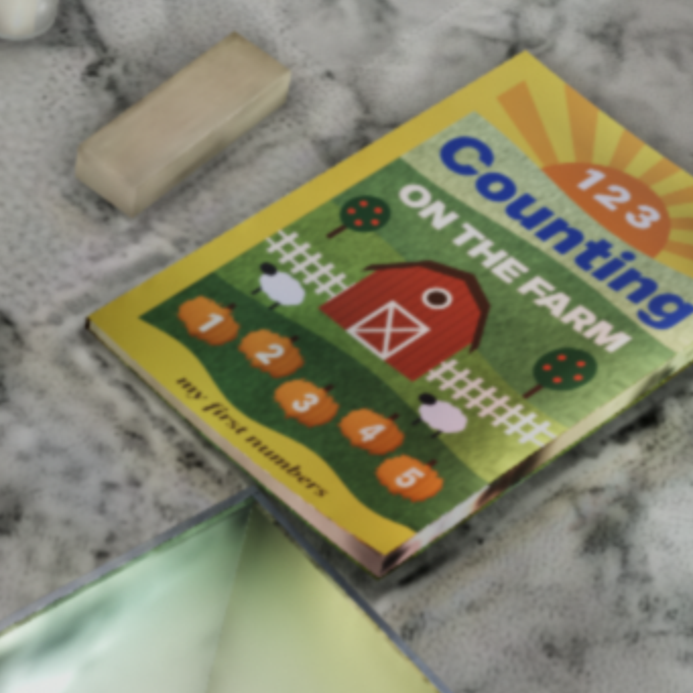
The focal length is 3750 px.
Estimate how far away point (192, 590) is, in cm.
96.5
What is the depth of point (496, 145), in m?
1.200
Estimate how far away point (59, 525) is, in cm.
108.9
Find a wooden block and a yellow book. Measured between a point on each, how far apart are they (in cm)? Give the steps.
Wooden block: pixel (131, 179), depth ≈ 115.8 cm
Yellow book: pixel (419, 320), depth ≈ 114.5 cm
Offset across the image ≈ 9.9 cm
Depth offset = 115.8 - 114.5 = 1.3 cm
Straight-line distance = sqrt(offset across the image^2 + depth offset^2) = sqrt(9.9^2 + 1.3^2) = 10.0 cm
